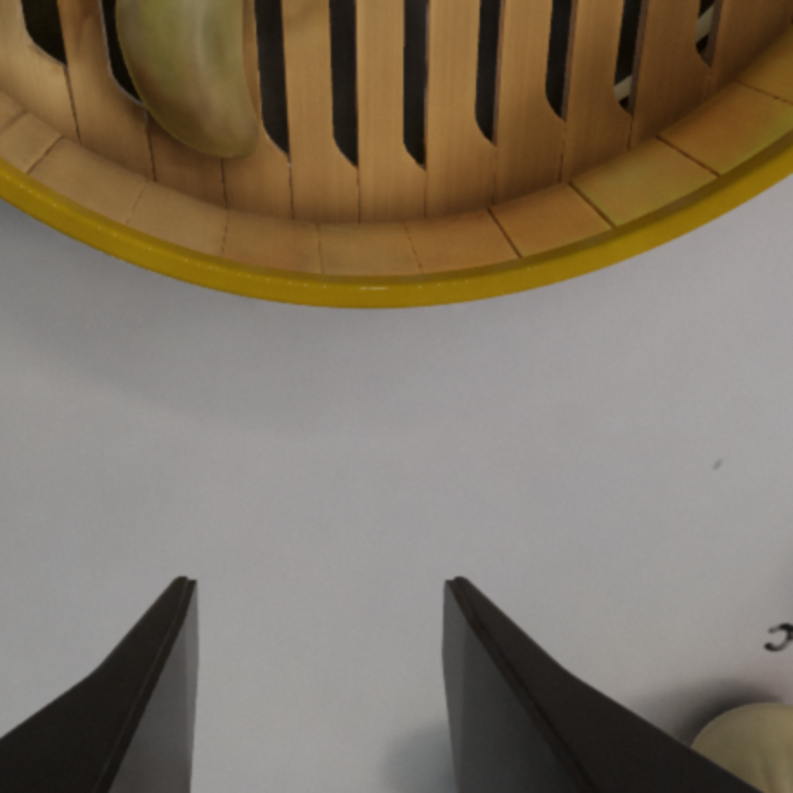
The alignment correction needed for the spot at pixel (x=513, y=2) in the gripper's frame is 3.8 cm right and 9.4 cm up.
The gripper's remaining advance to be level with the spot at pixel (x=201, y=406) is 12.9 cm.
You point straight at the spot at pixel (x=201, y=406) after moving 2.7 cm left and 0.8 cm up.
